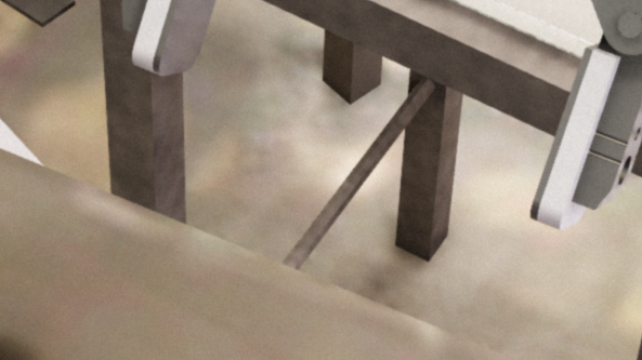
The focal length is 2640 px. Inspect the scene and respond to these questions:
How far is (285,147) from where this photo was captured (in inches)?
66.44

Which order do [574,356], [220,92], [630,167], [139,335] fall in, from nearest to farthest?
[139,335]
[630,167]
[574,356]
[220,92]

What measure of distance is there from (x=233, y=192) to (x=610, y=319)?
0.250m

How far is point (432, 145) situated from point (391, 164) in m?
0.137

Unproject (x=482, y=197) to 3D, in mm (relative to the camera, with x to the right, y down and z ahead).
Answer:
(102, 11, 1667)

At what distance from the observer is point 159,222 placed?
0.292 meters

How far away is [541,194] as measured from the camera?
52.9 centimetres

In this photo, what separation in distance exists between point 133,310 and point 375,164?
1.186m

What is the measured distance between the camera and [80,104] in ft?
5.593

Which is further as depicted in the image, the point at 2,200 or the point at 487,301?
the point at 487,301

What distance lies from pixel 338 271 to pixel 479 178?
0.117 metres

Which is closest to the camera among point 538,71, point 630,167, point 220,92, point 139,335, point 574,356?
point 139,335

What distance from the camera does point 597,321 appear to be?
5.285 feet

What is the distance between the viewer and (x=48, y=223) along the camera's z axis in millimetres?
292

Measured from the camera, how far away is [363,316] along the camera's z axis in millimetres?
285

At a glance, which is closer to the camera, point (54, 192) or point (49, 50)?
point (54, 192)

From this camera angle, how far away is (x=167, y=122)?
1.139 metres

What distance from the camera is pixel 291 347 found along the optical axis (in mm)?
282

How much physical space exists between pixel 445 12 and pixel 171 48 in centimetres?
43.3

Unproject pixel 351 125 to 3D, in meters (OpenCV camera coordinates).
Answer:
(0.020, -0.035, 1.700)

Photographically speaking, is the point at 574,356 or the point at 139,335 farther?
the point at 574,356

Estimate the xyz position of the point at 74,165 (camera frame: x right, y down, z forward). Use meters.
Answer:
(-0.157, -0.009, 1.674)
